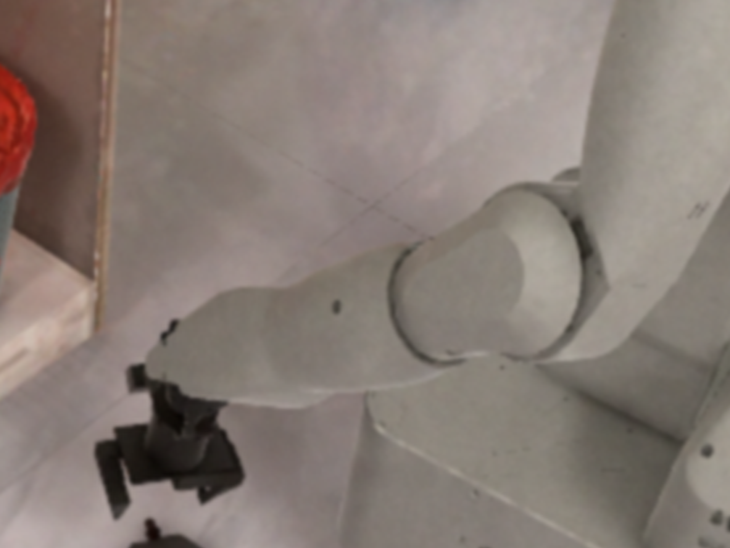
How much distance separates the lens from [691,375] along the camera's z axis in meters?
1.32

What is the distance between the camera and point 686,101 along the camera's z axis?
0.86 metres

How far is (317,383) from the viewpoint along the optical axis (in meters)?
1.14

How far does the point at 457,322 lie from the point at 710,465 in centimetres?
31.4

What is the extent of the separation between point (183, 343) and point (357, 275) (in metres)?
0.23

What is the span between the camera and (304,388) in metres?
1.17

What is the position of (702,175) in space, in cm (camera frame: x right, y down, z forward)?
(19.6, -5.7, 88.3)

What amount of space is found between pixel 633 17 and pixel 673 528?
50.2cm

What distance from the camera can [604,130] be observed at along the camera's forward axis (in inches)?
35.22

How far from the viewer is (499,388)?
1.38 m

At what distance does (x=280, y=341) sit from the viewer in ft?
3.75

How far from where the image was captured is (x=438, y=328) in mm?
1003

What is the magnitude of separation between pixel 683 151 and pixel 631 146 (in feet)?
0.10

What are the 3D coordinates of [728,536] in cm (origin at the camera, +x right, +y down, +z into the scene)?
(28.5, 20.6, 117.9)

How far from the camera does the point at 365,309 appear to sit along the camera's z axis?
1.06 meters

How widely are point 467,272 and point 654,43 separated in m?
0.20

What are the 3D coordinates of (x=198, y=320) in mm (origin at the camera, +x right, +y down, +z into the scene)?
(-140, 39, 1238)
